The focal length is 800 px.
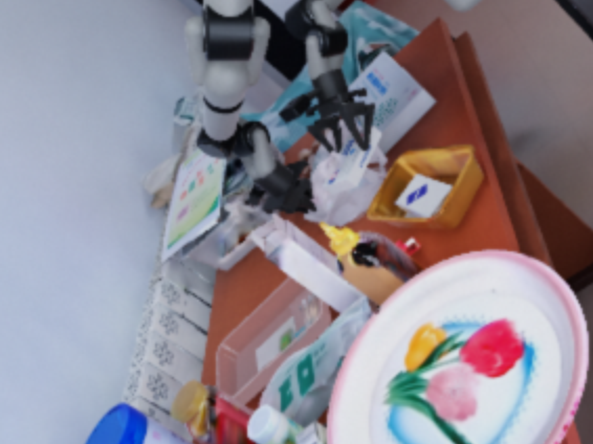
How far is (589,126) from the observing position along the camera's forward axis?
7.860ft

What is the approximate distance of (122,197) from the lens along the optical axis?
1.961 meters

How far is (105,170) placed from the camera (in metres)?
1.980

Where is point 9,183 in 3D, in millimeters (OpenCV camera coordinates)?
(-615, -85, 1688)

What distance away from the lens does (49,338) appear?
1.509m

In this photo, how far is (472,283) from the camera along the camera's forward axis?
40.13 inches

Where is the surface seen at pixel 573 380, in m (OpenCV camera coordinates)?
(0.271, 0.154, 0.809)

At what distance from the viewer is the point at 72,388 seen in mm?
1477

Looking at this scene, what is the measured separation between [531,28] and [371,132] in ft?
6.204

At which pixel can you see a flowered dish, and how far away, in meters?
(514,338), 0.931 meters

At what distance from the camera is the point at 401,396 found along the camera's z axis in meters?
1.002

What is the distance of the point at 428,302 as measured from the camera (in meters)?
1.055
